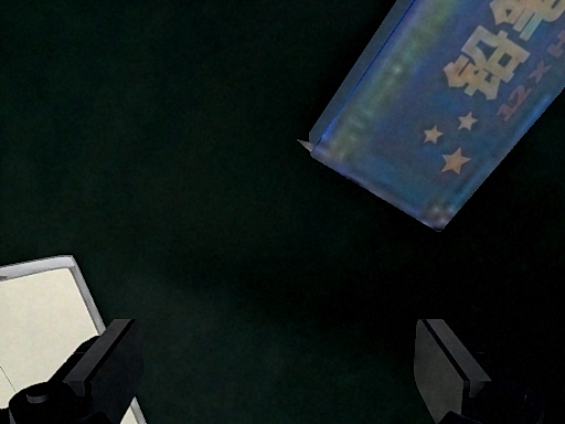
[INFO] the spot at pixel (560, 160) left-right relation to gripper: Right.
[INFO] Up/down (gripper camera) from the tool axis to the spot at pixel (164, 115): Up.
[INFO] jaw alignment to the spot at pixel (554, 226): 11cm to the right, 3cm up.
